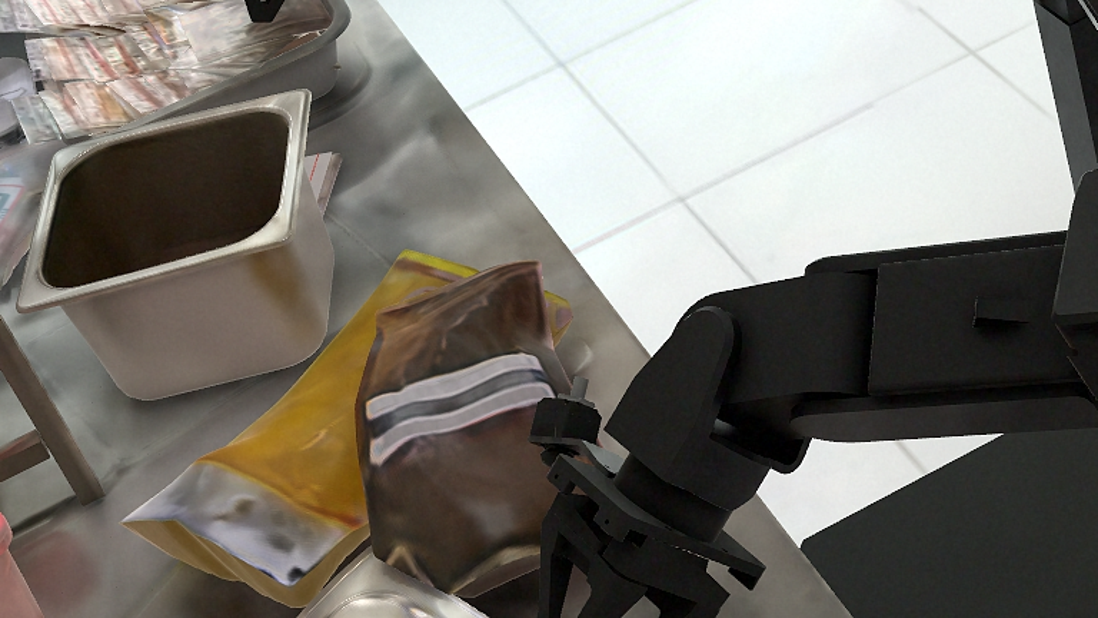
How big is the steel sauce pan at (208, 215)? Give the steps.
Physical size ≈ 19.1 cm
Edges: (18, 291), (324, 222)
Apparent size = sqrt((324 - 18)^2 + (291 - 222)^2) = 314 px
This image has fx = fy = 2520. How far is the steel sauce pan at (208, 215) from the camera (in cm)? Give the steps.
Distance from the camera = focal length * physical size / apparent size = 2520 * 19.1 / 314 = 153.3 cm
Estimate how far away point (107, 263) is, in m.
1.59
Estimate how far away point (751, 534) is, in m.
1.29
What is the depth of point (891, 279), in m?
1.12
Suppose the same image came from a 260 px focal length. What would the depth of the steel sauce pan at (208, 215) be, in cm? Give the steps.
Distance from the camera = focal length * physical size / apparent size = 260 * 19.1 / 314 = 15.8 cm
